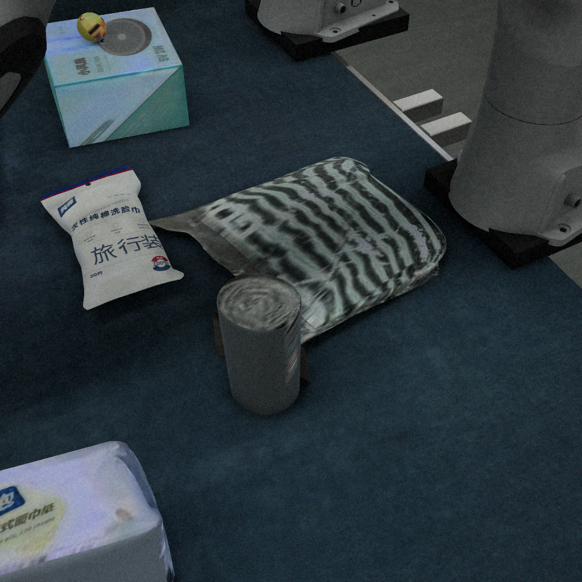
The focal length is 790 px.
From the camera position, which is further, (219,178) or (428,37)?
(428,37)

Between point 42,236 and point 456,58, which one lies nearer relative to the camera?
point 42,236

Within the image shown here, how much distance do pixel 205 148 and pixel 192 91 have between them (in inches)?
5.40

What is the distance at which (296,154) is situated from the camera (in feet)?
3.358

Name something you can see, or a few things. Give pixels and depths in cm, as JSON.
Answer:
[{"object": "small yellow toy", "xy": [90, 23], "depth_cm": 100.7}, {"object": "white packet", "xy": [110, 246], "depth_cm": 83.7}]

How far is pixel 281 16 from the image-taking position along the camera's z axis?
1176 mm

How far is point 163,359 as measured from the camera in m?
0.787

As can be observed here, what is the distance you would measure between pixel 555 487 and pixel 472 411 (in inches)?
3.94

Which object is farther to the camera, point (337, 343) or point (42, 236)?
point (42, 236)

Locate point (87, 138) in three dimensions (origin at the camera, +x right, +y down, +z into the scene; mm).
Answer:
(-266, -199, 1026)

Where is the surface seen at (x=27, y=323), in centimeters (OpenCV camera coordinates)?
(-27.5, 3.4, 81.9)

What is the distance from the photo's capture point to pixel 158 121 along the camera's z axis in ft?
3.423

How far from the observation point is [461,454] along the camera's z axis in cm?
71.4

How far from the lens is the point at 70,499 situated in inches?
22.31

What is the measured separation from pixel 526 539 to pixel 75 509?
36.8cm

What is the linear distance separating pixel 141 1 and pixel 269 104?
37.3 centimetres

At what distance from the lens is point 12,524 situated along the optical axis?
1.808 feet

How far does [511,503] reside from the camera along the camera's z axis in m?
0.680
